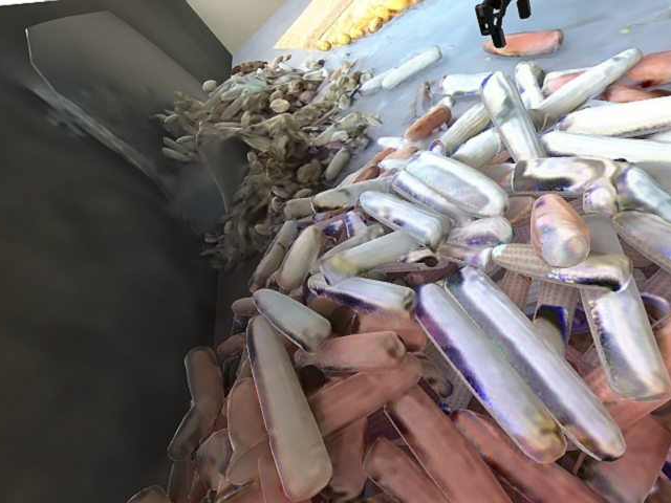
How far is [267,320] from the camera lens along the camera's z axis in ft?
1.31

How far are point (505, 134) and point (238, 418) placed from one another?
0.47m

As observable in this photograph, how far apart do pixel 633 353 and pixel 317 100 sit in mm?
1221

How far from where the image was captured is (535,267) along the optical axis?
0.28m

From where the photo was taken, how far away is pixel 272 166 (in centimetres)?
90.1

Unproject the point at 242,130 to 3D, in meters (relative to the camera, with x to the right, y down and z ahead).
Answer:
(-0.295, -0.384, 1.013)

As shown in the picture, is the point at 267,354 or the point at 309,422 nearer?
the point at 309,422

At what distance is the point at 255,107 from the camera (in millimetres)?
1214

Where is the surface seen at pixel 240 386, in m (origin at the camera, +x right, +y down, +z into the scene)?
(-0.107, 0.152, 0.361)

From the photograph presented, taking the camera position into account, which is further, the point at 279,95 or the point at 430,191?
the point at 279,95

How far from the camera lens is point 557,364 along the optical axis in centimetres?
26.2

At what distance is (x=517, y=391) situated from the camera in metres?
0.26

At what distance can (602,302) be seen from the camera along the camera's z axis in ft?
0.83

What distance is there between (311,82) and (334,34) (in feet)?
1.82

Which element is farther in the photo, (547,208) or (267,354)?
(267,354)

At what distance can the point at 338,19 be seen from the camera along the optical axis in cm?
178.5

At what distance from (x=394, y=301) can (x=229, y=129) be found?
0.98m
